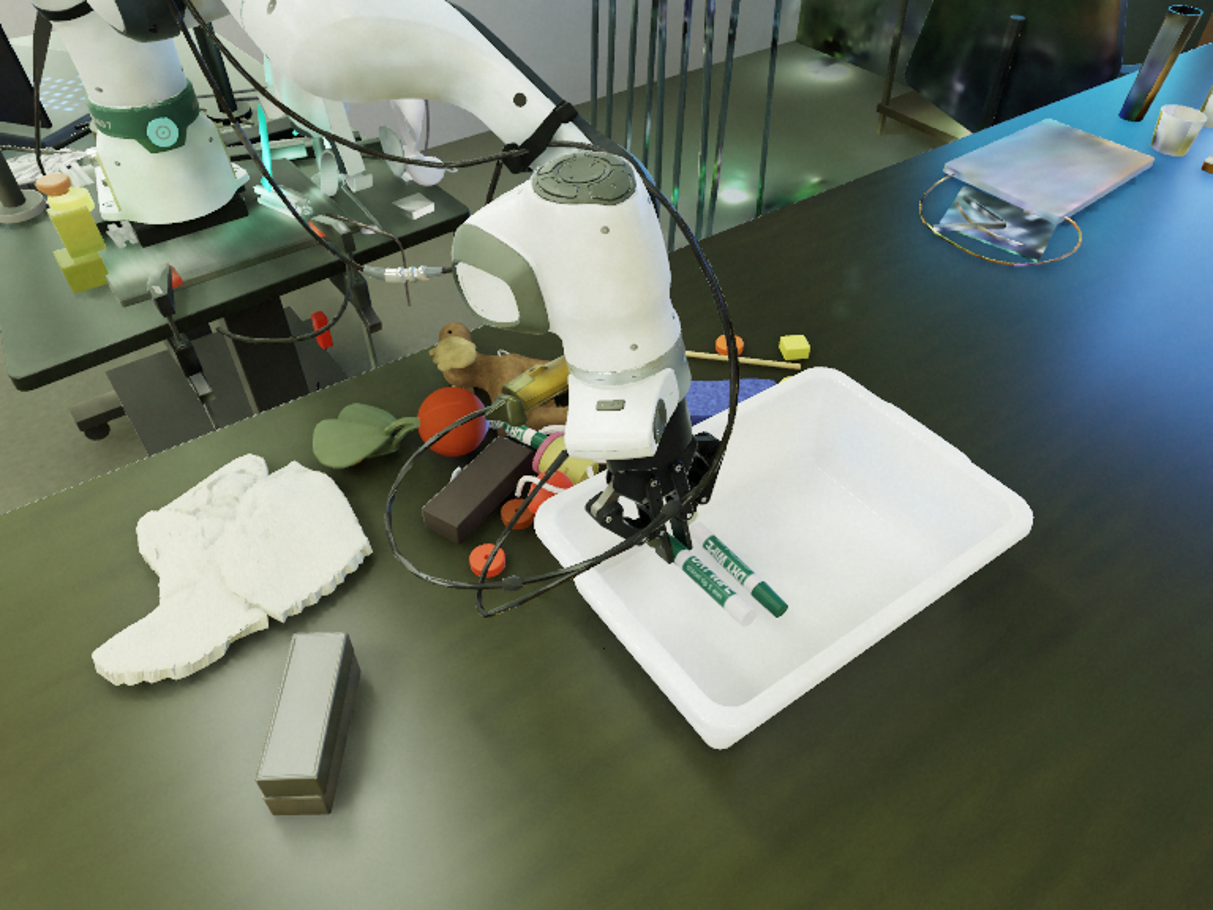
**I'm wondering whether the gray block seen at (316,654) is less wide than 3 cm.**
no

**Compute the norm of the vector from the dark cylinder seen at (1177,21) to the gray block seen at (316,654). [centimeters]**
164 cm

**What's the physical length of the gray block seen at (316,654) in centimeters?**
13 cm

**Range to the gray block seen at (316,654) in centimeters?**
71 cm

